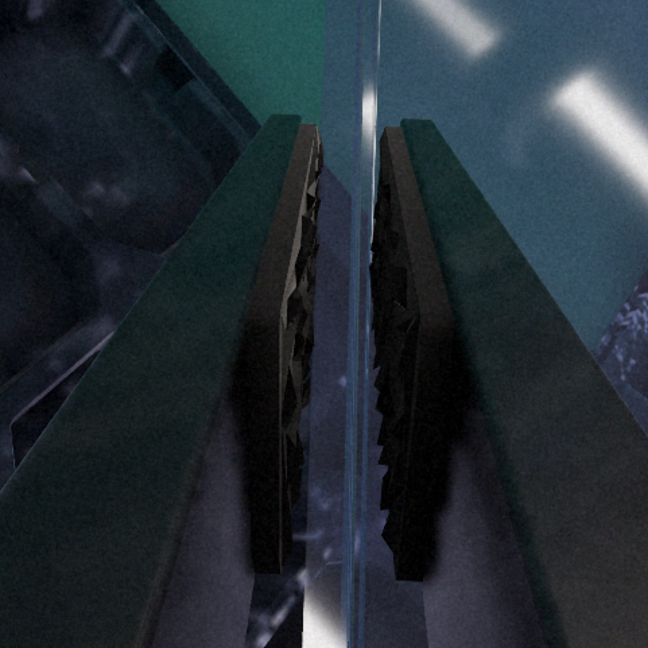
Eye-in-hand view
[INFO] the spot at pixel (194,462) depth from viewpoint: 2.9 centimeters
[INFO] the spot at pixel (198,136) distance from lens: 20.0 centimeters
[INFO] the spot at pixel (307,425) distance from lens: 20.2 centimeters
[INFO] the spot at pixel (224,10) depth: 22.3 centimeters
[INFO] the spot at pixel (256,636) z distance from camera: 16.9 centimeters
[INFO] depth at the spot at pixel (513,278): 4.6 centimeters
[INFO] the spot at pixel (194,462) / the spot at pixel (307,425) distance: 17.4 centimeters
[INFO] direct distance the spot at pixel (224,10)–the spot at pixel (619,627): 23.3 centimeters
